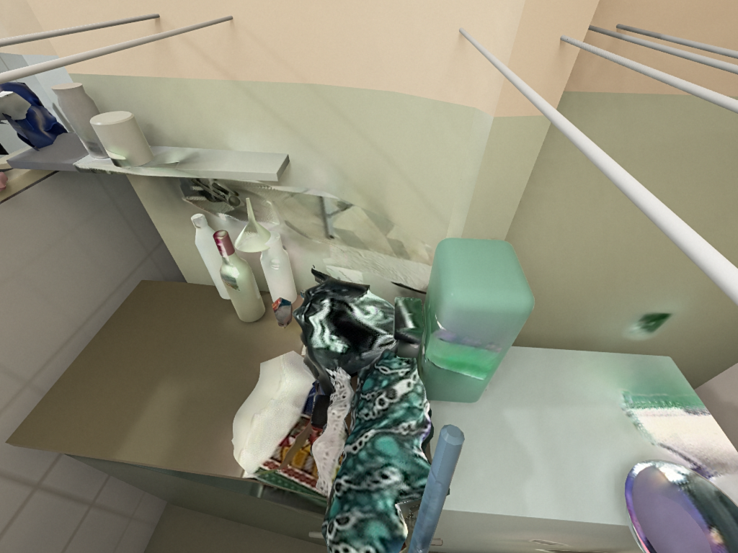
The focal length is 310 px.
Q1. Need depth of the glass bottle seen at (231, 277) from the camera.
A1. 32.4 inches.

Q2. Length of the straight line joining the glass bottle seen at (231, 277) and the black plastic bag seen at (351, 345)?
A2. 14.8 inches.

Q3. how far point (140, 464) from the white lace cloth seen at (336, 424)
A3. 18.2 inches.

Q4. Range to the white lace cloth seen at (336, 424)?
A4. 25.3 inches.

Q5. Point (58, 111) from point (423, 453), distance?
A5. 51.7 inches.

